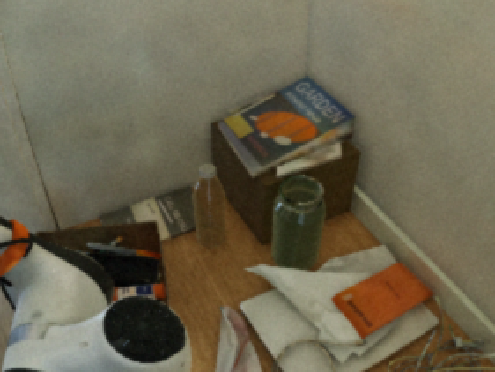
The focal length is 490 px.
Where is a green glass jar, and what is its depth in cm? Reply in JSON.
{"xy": [291, 231], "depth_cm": 80.8}
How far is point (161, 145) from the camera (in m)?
0.982
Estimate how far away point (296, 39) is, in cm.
100.1
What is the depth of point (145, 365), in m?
0.353
